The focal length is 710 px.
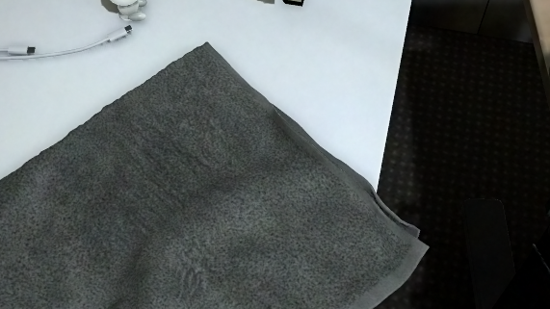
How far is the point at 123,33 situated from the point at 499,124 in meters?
1.32

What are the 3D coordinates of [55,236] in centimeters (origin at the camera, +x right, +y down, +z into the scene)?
(-19.7, 7.3, 64.0)

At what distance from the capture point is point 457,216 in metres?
1.71

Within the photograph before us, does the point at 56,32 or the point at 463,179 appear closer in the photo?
the point at 56,32

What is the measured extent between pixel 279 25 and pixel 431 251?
1006mm

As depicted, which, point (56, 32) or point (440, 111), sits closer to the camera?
point (56, 32)

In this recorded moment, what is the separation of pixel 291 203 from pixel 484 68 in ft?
4.78

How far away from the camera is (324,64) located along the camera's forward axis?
0.77 metres

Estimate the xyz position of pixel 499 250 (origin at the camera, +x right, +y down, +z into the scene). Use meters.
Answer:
(0.490, 0.210, 1.552)

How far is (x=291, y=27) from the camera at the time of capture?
795 millimetres

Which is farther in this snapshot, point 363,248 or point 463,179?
point 463,179

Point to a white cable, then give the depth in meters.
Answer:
(113, 34), 0.773 meters

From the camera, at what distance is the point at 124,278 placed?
0.61 m

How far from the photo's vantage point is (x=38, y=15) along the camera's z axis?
0.80 meters

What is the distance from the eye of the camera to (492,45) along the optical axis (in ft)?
6.61

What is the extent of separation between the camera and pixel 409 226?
655 millimetres

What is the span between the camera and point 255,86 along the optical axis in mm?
749

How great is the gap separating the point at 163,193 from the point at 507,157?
1.34 meters
